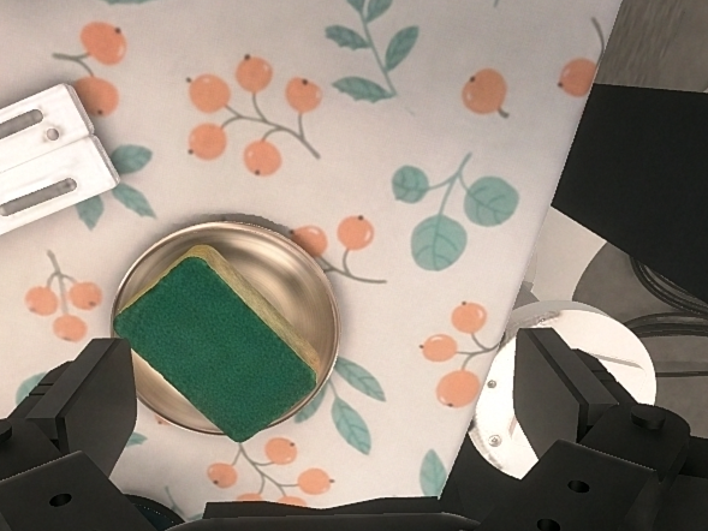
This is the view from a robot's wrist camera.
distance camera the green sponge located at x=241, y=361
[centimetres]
About 37.8 cm.
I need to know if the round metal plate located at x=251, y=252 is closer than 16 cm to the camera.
No.
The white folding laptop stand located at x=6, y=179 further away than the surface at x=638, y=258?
No.
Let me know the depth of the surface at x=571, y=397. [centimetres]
About 11.5 cm.
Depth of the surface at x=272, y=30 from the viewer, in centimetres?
About 35.6 cm.
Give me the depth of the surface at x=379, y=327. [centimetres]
About 41.2 cm.
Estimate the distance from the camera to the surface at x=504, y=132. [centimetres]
About 38.0 cm.
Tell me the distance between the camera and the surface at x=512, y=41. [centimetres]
About 36.5 cm.
